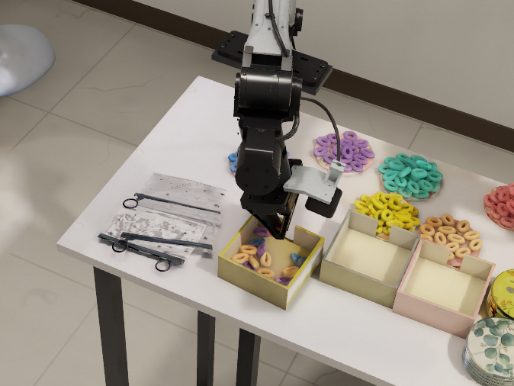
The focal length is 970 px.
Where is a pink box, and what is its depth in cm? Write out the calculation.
Pixel: (441, 287)
Endpoints: (405, 273), (481, 302)
Size in the image = √((481 - 405)² + (302 - 273)²) = 81 px
Physical size ≈ 11.5 cm
Distance = focal length × physical size / size in the image = 970 × 11.5 / 81 = 137.7 cm
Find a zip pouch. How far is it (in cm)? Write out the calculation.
Pixel: (151, 229)
Endpoints: (127, 225), (220, 223)
Size in the image = √((220 - 127)² + (225 - 223)²) = 93 px
Physical size ≈ 14.3 cm
Distance = focal length × physical size / size in the image = 970 × 14.3 / 93 = 149.2 cm
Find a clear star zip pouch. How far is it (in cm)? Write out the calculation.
Pixel: (165, 188)
Endpoints: (136, 190), (226, 194)
Size in the image = √((226 - 136)² + (194 - 190)²) = 90 px
Physical size ≈ 14.1 cm
Distance = focal length × physical size / size in the image = 970 × 14.1 / 90 = 152.0 cm
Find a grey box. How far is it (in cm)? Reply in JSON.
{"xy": [385, 263], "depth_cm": 146.9}
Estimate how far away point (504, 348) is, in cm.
134.0
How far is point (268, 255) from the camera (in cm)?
145.5
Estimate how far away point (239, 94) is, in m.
1.246
